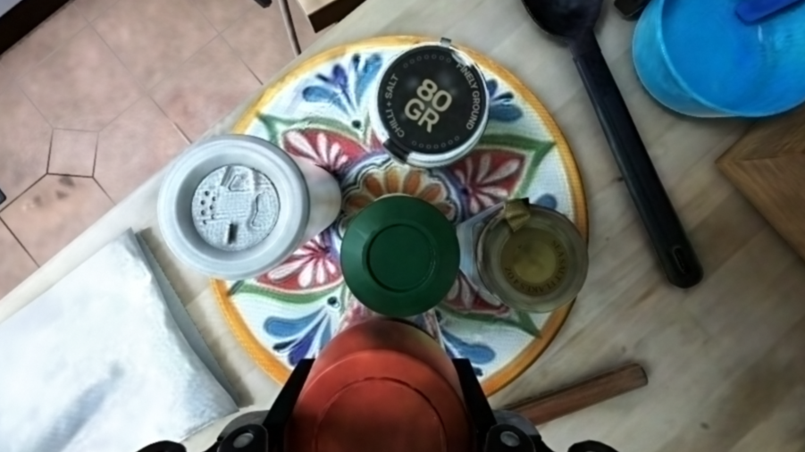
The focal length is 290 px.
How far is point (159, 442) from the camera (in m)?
0.076
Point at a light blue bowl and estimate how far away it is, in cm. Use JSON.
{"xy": [688, 58], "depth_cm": 22.2}
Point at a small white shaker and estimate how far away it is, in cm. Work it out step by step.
Position in the image: (238, 195)
Edge pixels: (199, 142), (287, 258)
Span in the image = sqrt((287 - 199)^2 + (258 - 142)^2) = 146 px
Physical span ≈ 5.0 cm
Depth = focal length * physical span / span in the image = 290 * 5.0 / 146 = 9.9 cm
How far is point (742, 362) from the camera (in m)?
0.216
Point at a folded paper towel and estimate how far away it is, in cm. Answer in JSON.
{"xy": [116, 391], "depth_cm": 20.1}
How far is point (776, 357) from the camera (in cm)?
21.7
